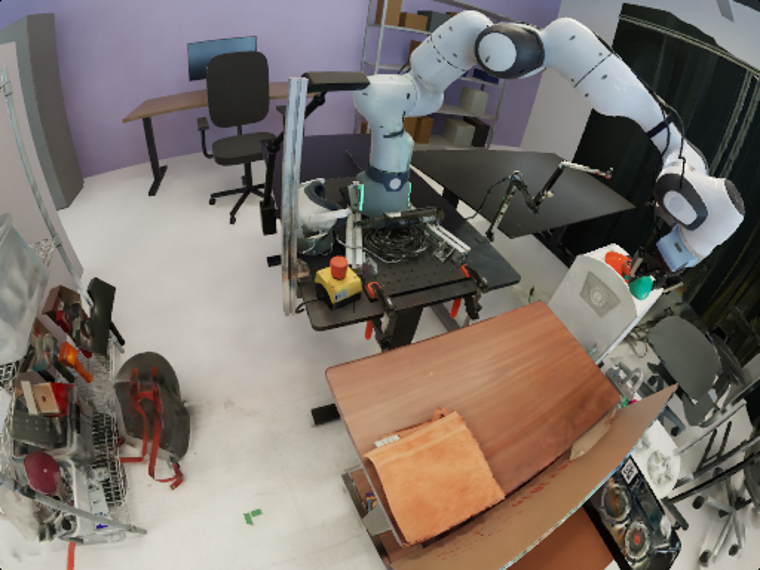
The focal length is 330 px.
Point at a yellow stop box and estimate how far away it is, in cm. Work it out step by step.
Pixel: (337, 293)
Edge pixels: (317, 298), (354, 273)
Span in the image = √((354 − 317)² + (298 − 273)²) = 45 px
Real span ≈ 9.6 cm
Distance from the camera = focal length × real span / span in the image = 330 × 9.6 / 45 = 70.4 cm
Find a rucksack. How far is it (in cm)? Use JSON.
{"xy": [152, 389], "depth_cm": 100.7}
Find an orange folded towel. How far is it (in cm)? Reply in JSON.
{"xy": [444, 490], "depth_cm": 41.1}
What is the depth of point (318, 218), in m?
0.747
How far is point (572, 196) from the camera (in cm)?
149.6
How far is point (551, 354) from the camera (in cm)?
67.2
